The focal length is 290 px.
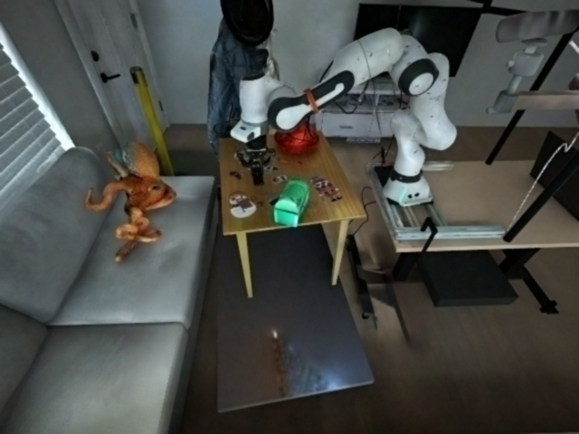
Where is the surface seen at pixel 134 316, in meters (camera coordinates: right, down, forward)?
(-0.688, 0.439, 1.267)

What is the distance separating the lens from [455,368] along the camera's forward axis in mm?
1558

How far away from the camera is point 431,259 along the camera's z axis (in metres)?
1.844

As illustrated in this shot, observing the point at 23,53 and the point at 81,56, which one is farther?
the point at 81,56

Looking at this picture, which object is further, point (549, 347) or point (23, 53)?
point (549, 347)

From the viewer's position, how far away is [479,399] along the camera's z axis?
1.459m

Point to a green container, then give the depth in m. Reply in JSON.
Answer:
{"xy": [289, 202], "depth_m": 0.899}

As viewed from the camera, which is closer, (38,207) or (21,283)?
(21,283)

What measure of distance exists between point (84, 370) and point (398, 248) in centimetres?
133.1

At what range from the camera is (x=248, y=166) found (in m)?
1.038

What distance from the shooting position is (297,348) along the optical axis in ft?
3.893

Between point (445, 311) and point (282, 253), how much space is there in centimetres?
111.8

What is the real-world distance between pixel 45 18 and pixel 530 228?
262.9 cm

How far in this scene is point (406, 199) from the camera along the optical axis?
1.306 m

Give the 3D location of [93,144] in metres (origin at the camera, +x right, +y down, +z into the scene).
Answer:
(-1.316, -0.489, 1.921)

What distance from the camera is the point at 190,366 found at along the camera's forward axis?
1.428 m

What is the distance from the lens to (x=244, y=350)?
3.860 ft

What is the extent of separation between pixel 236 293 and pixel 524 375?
160.8 centimetres
